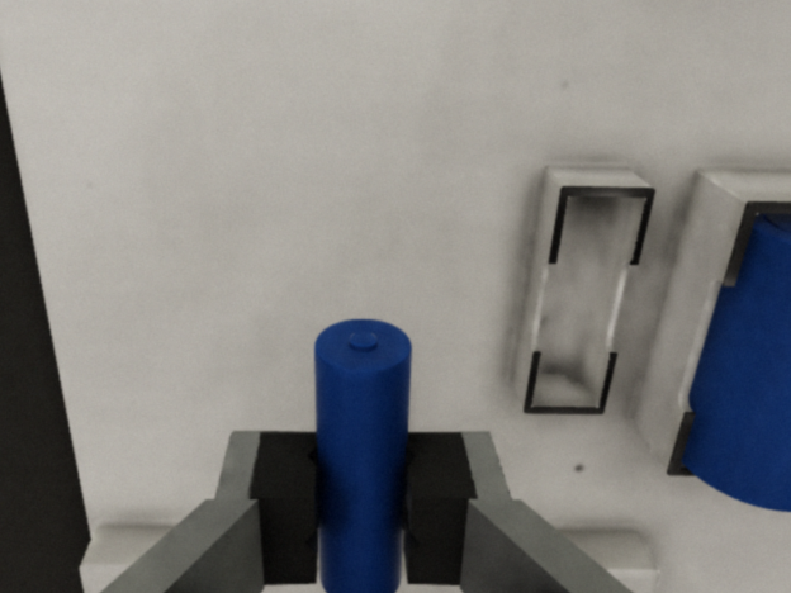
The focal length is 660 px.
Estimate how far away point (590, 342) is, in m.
0.15
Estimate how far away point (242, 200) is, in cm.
14.2
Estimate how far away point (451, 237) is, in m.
0.15
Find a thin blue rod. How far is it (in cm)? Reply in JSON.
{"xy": [361, 414], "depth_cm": 9.7}
